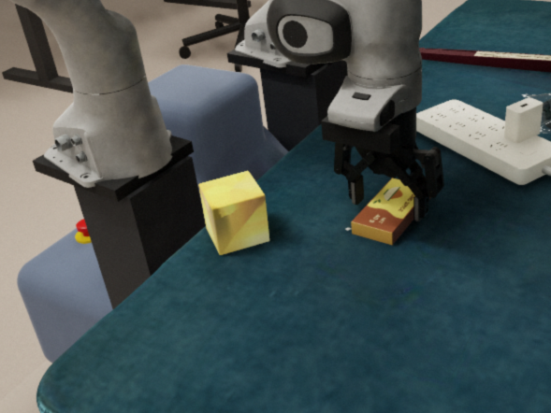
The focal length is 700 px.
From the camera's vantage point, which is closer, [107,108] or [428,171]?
[428,171]

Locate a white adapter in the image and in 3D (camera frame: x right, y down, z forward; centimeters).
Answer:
(527,127), at (36.5, -11.5, 100.7)

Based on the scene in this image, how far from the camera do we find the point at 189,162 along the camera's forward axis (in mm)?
1152

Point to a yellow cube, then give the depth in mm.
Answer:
(243, 196), 890 mm

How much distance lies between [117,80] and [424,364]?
1.944 ft

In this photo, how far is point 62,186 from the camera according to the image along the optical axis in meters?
2.484

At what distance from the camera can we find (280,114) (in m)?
1.494

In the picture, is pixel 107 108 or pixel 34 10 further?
pixel 107 108

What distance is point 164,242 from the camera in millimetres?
1154

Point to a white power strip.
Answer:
[483, 147]

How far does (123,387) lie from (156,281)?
6.80 inches

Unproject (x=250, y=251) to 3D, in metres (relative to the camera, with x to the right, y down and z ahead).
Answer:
(-0.033, 0.059, 0.916)

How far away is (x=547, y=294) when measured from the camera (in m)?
0.785

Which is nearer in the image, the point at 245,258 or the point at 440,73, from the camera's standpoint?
the point at 245,258

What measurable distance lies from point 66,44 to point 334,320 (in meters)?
0.539

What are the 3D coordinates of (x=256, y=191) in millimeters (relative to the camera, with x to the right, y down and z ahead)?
(-24, -20, 898)

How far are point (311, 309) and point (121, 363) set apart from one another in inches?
8.70

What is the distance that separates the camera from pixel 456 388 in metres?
0.690

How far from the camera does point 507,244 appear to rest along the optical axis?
86.9 centimetres

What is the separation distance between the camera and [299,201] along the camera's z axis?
100.3cm
